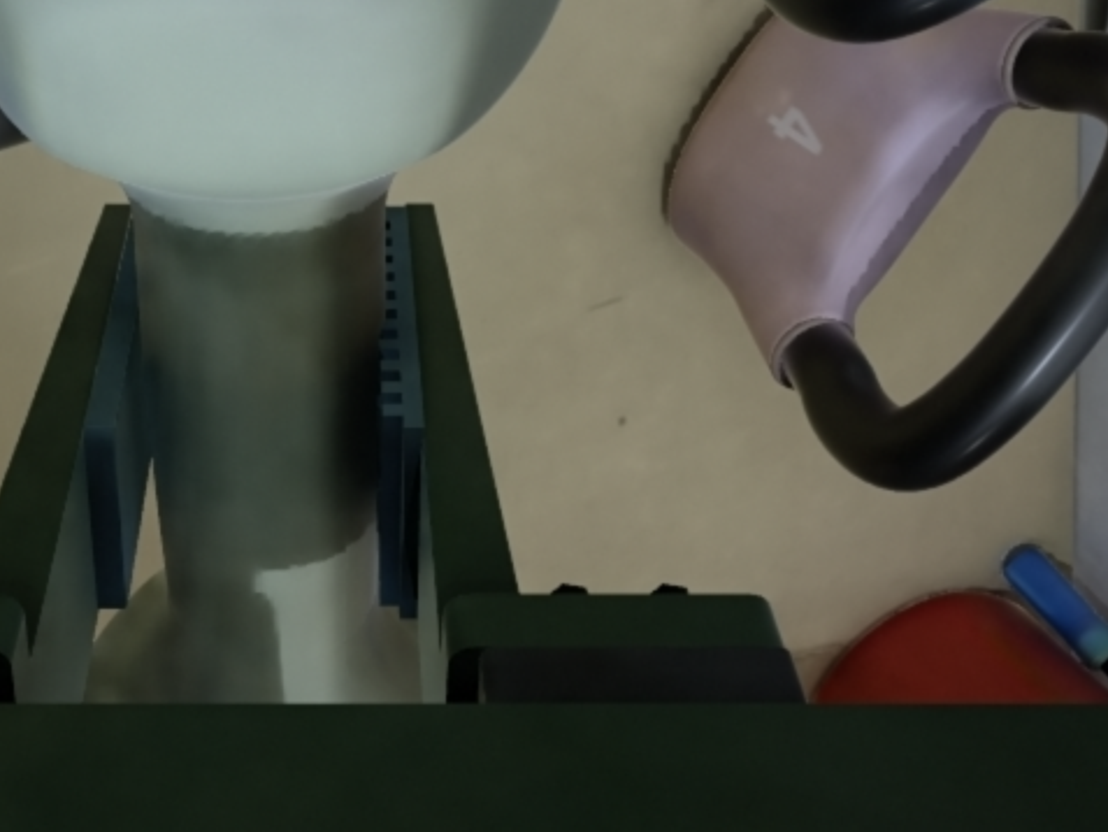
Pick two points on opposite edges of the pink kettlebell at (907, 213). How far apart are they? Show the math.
Actual size ~ 14.7 cm
Edges: (780, 384), (1056, 16)
Size in the image = sqrt((1056 - 780)**2 + (384 - 16)**2) = 460 px
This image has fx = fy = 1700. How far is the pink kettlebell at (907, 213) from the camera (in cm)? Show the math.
Depth = focal length * actual size / size in the image = 1700 * 14.7 / 460 = 54.3 cm
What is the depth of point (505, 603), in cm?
13.2
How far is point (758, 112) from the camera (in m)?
0.60
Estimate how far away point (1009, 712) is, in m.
0.12
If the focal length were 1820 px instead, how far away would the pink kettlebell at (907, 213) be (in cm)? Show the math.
Depth = focal length * actual size / size in the image = 1820 * 14.7 / 460 = 58.2 cm
